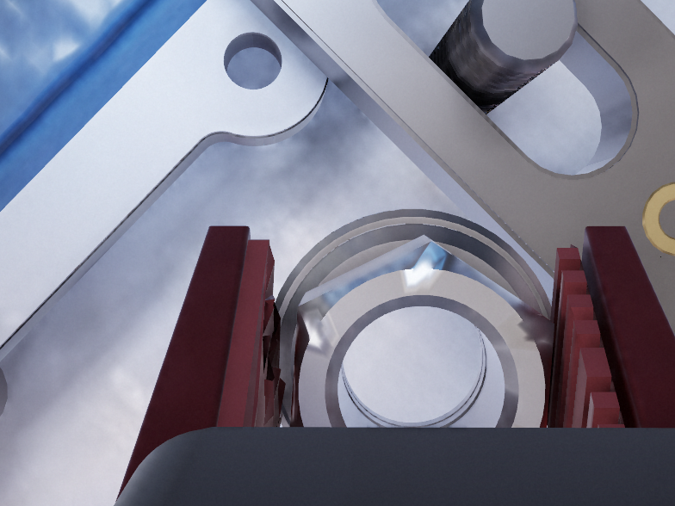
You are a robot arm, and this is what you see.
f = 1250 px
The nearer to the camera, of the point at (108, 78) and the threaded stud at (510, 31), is the threaded stud at (510, 31).
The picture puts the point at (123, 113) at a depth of twenty-one centimetres.
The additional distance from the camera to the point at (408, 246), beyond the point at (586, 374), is two centimetres.
